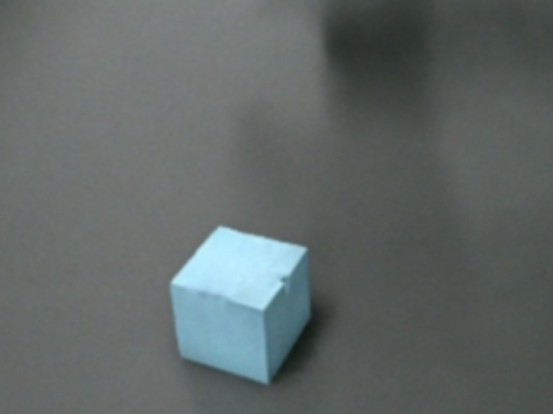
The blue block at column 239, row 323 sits 533 mm from the camera.
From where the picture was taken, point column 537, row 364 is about 556 mm away.
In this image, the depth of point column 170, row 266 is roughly 641 mm.
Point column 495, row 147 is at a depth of 731 mm.
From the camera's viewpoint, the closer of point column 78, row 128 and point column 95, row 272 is point column 95, row 272.
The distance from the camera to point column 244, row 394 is 549 mm.
